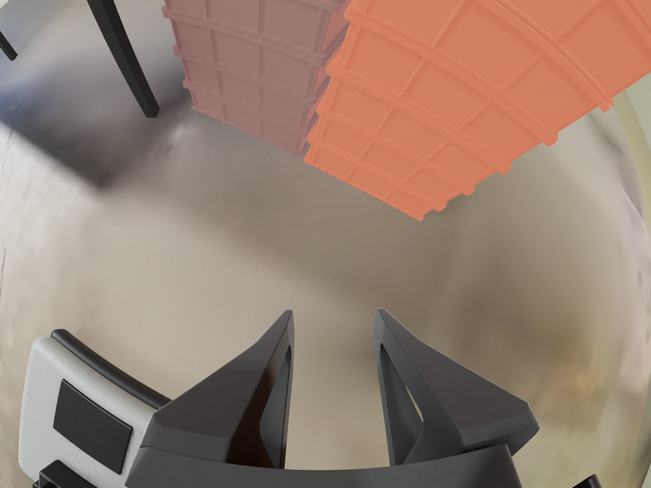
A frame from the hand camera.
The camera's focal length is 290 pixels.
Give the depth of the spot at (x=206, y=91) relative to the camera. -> 667 millimeters
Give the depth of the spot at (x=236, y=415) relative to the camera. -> 49 millimeters
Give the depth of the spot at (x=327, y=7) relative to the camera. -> 330 millimeters
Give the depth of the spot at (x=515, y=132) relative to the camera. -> 398 millimeters
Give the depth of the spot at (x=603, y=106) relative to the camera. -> 242 millimeters
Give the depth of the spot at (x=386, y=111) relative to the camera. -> 502 millimeters
